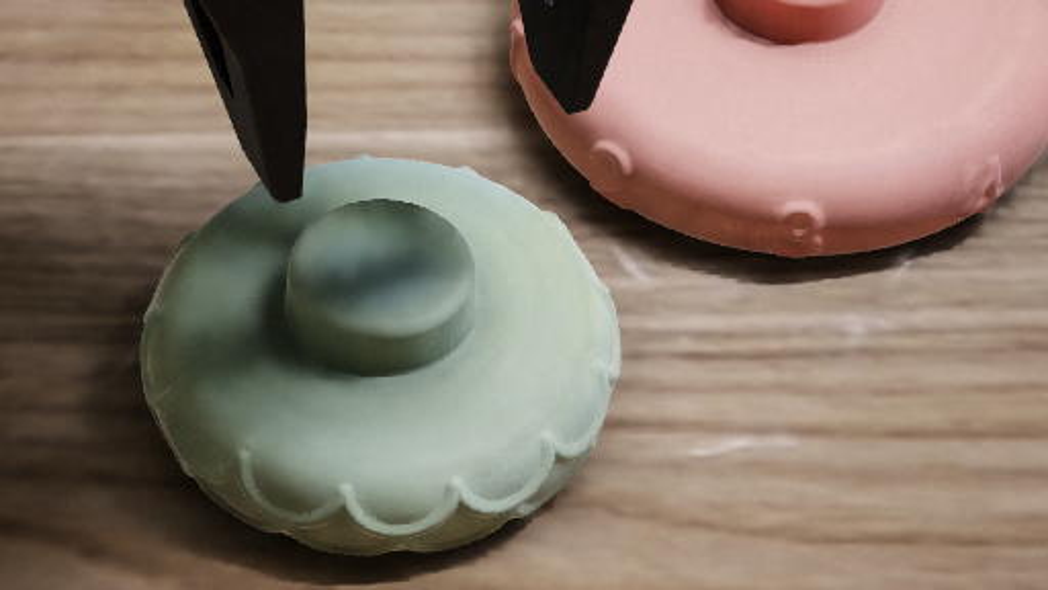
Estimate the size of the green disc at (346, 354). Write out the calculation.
Physical size ≈ 6.6 cm
Opposite edges: (141, 354), (620, 354)
Size in pixels = 620 - 141 = 479 px
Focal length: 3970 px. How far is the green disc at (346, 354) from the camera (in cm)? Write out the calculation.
Distance = focal length × physical size / size in pixels = 3970 × 6.6 / 479 = 54.7 cm
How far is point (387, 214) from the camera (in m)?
0.550
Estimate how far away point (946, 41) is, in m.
0.589
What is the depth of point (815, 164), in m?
0.573
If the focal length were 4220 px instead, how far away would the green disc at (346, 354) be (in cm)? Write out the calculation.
Distance = focal length × physical size / size in pixels = 4220 × 6.6 / 479 = 58.1 cm
